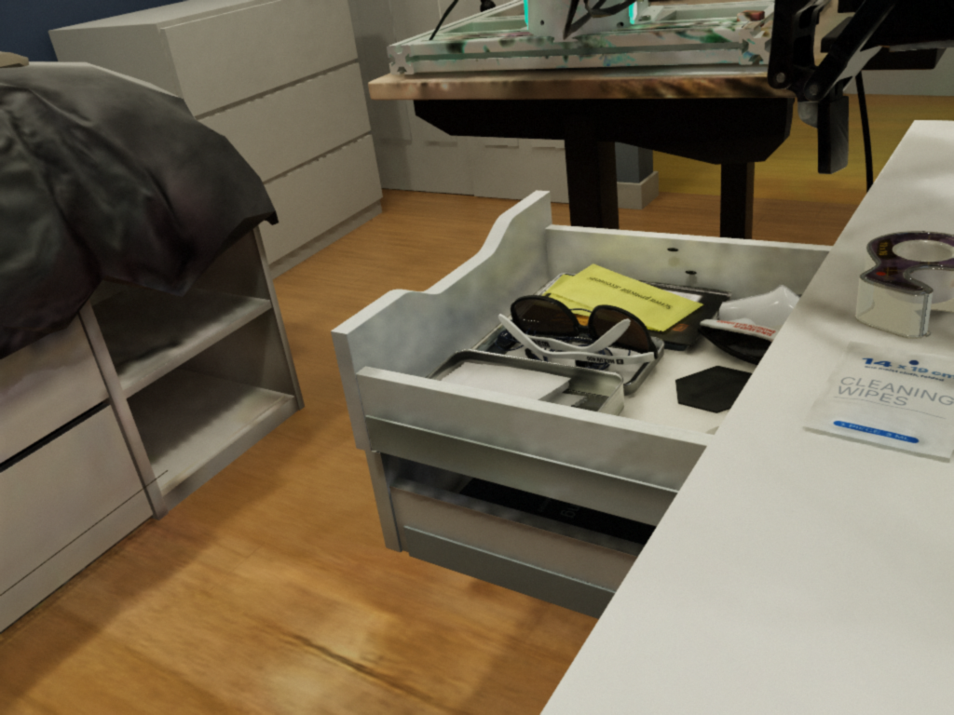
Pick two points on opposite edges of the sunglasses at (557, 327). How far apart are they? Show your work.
Physical size ≈ 12.5 cm
Endpoints: (500, 320), (651, 341)
Size in the image = √((651 − 500)² + (341 − 320)²) = 152 px
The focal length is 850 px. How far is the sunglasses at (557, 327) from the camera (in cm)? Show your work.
Distance = focal length × physical size / size in the image = 850 × 12.5 / 152 = 69.9 cm
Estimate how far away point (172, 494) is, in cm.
162.9
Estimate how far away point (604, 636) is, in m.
0.27
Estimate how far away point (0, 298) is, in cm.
123.2
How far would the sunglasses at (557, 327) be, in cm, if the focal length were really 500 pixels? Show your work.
Distance = focal length × physical size / size in the image = 500 × 12.5 / 152 = 41.1 cm
